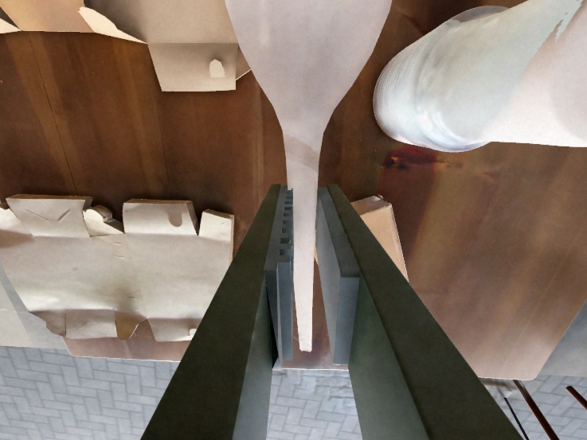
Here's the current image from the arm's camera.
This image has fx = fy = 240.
Is the surface at (77, 274) more distant from the camera than 20 cm? (yes/no)
Yes.
Between the flattened cardboard at pixel (172, 278) and the surface at (72, 70), how far is it?
~26.7 cm.
I'm trying to tell which is farther from the camera, the flattened cardboard at pixel (172, 278) or the surface at (513, 109).
The flattened cardboard at pixel (172, 278).
Let me know the depth of the surface at (84, 264).
~33.1 cm.
Estimate the distance between the camera and the surface at (425, 117).
~17.4 cm.
